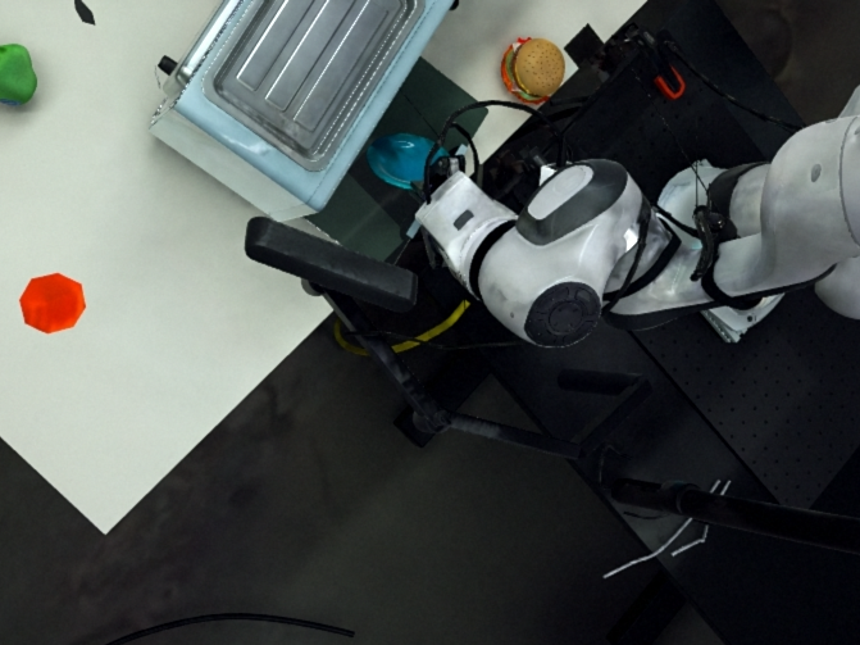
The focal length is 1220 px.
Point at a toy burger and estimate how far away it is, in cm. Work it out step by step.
Pixel: (523, 75)
Endpoints: (511, 92), (554, 44)
Apparent size = sqrt((554 - 511)**2 + (92 - 44)**2) = 64 px
True size ~ 7.8 cm
Depth = focal length * true size / apparent size = 1220 * 7.8 / 64 = 148.7 cm
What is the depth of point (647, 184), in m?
1.613
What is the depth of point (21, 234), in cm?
134.9
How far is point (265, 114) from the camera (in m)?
1.241
